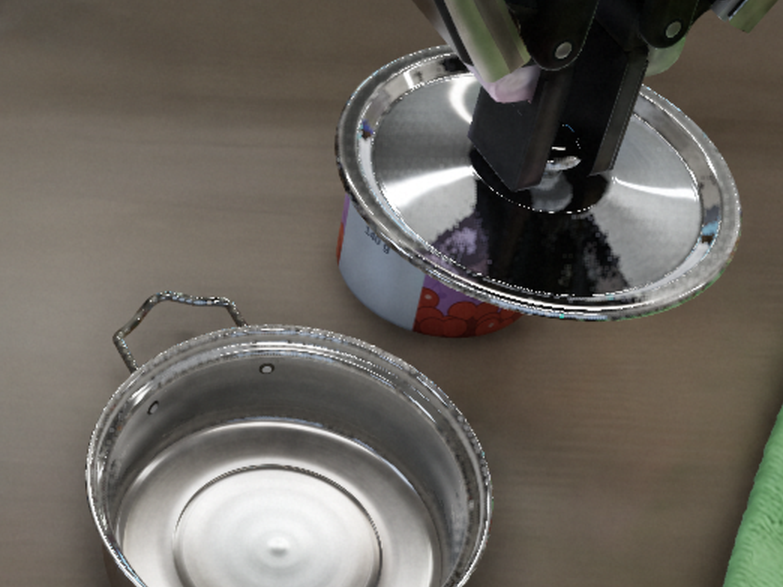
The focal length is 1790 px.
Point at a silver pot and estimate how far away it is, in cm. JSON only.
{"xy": [344, 461], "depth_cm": 48.0}
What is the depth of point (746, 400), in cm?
52.1
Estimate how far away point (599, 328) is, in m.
0.535
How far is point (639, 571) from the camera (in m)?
0.468
